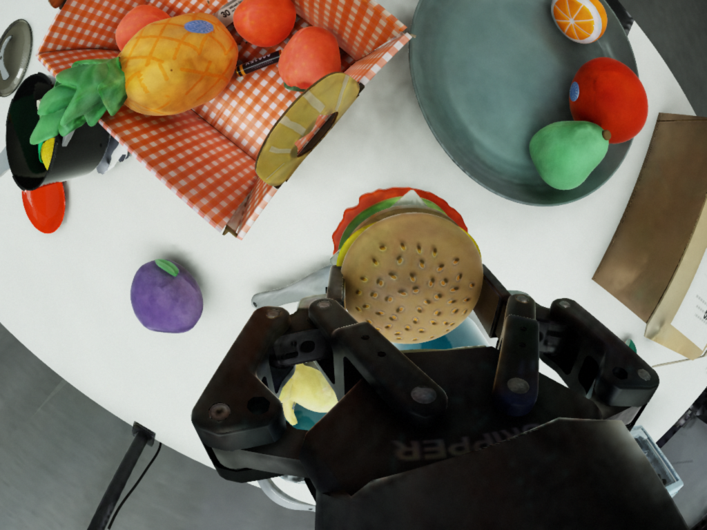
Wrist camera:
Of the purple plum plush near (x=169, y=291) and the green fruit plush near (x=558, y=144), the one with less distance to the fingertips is the green fruit plush.
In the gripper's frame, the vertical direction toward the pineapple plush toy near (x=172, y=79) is up.
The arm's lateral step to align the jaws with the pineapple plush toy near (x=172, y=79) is 15 centimeters to the left.
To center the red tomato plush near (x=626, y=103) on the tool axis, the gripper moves 20 centimeters to the right and 12 centimeters up.
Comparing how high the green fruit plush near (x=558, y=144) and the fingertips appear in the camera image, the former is higher.
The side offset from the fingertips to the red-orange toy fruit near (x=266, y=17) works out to 9 centimeters to the left.
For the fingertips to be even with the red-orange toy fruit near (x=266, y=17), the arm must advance 10 centimeters.
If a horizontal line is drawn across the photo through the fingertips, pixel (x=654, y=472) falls below it.
